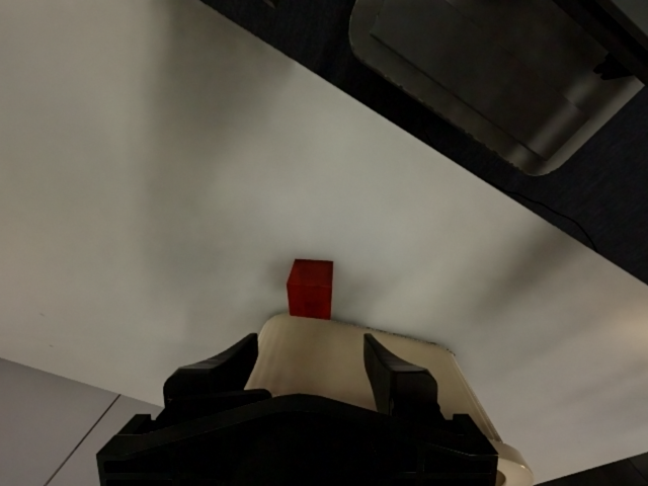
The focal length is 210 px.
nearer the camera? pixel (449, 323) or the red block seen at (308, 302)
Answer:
the red block seen at (308, 302)
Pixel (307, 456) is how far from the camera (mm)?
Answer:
71 mm
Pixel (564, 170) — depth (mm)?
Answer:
879 mm
